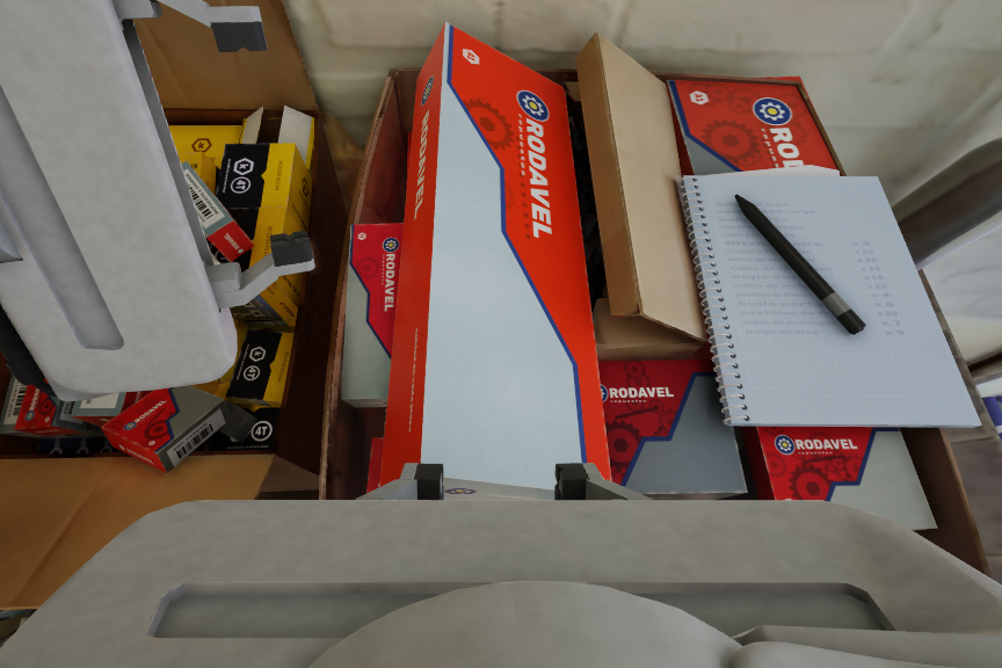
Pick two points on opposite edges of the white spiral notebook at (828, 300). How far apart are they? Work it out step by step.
True size ≈ 16.9 cm
Opposite edges: (706, 324), (923, 283)
Size in the image = sqrt((923 - 706)^2 + (324 - 283)^2) = 221 px
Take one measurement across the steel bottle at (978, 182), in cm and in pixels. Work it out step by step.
True size ≈ 8.9 cm
Opposite edges: (963, 154), (1001, 226)
Size in the image = sqrt((1001 - 963)^2 + (226 - 154)^2) = 81 px
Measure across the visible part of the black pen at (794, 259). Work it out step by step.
True size ≈ 13.2 cm
Opposite edges: (735, 195), (860, 331)
Size in the image = sqrt((860 - 735)^2 + (331 - 195)^2) = 185 px
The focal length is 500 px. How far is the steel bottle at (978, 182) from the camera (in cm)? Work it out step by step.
Depth = focal length * true size / size in the image = 500 * 8.9 / 81 = 54.9 cm
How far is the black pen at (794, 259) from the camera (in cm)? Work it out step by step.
Depth = focal length * true size / size in the image = 500 * 13.2 / 185 = 35.7 cm
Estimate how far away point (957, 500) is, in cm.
31.6
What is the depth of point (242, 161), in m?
0.440
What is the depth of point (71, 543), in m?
0.312
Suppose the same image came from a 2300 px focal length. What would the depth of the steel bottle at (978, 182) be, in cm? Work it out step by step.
Depth = focal length * true size / size in the image = 2300 * 8.9 / 81 = 252.7 cm
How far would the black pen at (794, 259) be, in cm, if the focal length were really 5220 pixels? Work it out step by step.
Depth = focal length * true size / size in the image = 5220 * 13.2 / 185 = 372.5 cm
